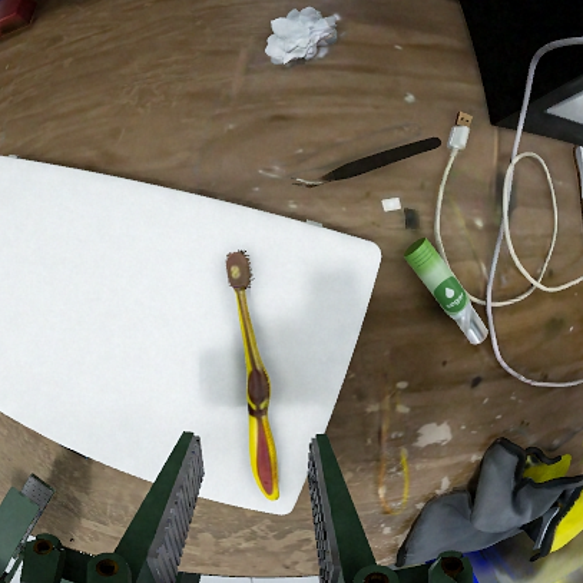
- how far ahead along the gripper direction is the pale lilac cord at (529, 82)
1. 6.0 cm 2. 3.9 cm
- 2.
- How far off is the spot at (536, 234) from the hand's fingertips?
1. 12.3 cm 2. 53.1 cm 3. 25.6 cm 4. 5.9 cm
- 3.
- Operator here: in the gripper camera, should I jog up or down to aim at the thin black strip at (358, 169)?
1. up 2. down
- 1.
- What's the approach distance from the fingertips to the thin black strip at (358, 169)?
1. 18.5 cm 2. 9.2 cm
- 2.
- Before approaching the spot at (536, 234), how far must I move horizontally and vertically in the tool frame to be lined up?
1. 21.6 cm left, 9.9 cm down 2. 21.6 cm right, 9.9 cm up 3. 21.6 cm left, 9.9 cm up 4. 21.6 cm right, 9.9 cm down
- 2.
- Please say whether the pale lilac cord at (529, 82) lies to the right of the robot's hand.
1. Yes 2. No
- 1.
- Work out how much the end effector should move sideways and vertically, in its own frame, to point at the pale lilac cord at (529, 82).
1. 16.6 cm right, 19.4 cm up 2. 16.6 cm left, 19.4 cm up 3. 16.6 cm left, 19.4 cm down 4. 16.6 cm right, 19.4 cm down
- 1.
